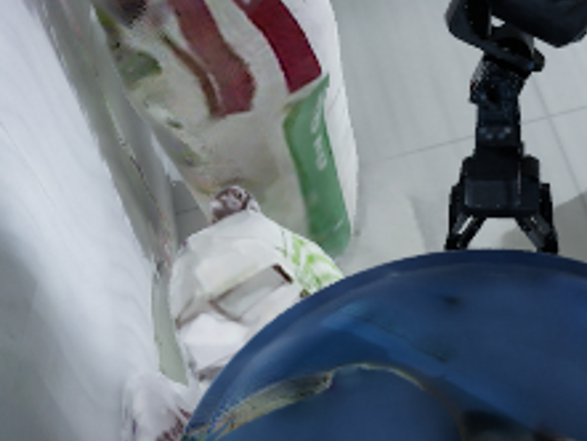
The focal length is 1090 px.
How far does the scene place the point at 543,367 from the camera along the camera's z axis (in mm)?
982

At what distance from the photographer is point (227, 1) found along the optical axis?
1.450m

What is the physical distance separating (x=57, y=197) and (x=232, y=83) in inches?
14.93

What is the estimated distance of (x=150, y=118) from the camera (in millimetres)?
1640

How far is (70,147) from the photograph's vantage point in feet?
4.552

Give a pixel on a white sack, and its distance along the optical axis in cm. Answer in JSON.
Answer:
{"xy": [256, 67], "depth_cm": 150.9}

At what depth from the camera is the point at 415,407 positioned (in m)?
0.977

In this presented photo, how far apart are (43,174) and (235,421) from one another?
1.315ft

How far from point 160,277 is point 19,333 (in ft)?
2.434

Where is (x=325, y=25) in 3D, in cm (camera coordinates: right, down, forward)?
(4.5, -27.9, 157.2)

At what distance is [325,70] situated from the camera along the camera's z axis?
5.067ft

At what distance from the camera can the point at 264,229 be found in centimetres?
163.3

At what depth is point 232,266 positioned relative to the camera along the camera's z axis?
5.144ft

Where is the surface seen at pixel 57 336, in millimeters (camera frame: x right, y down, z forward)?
(-246, 120, 1128)
